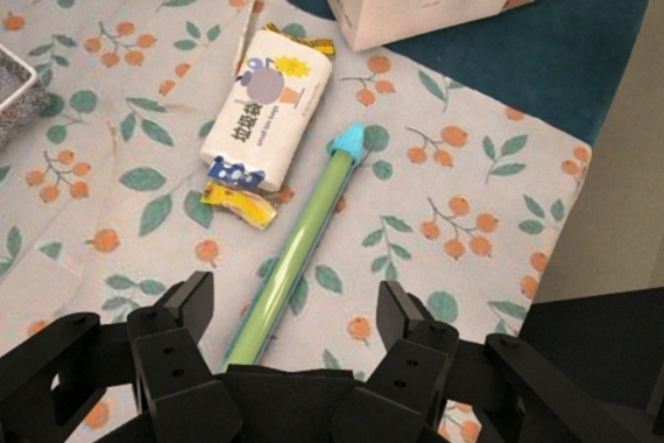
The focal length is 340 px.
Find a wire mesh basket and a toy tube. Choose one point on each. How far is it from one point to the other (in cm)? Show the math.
Wire mesh basket: at (18, 63), depth ≈ 35.2 cm
Toy tube: at (274, 301), depth ≈ 29.5 cm
Gap across the image ≈ 35.3 cm
Depth gap = 35.2 − 29.5 = 5.7 cm
Total distance = √(gap across the image² + depth gap²) = √(35.3² + 5.7²) = 35.8 cm
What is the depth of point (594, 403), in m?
0.076
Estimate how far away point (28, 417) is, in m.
0.075
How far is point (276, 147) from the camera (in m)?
0.338
